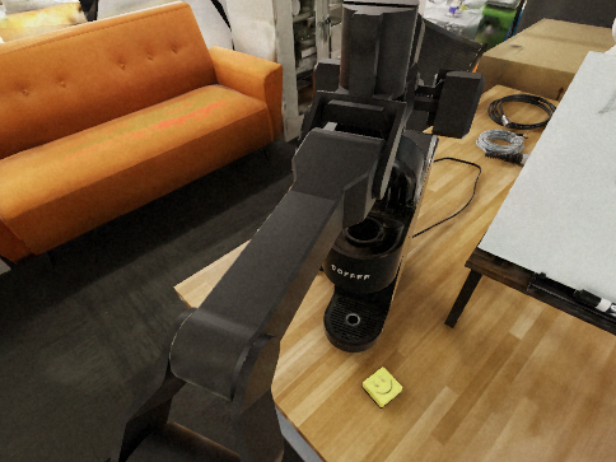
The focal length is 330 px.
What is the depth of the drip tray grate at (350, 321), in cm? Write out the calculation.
Physical span ≈ 11.1 cm
Edges: (325, 313), (378, 331)
Span in the image = √((378 - 325)² + (331 - 313)²) = 56 px
Depth = focal length × physical span / span in the image = 330 × 11.1 / 56 = 65.4 cm
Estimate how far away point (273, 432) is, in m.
0.18
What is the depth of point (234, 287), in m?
0.18
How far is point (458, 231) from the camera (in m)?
0.86
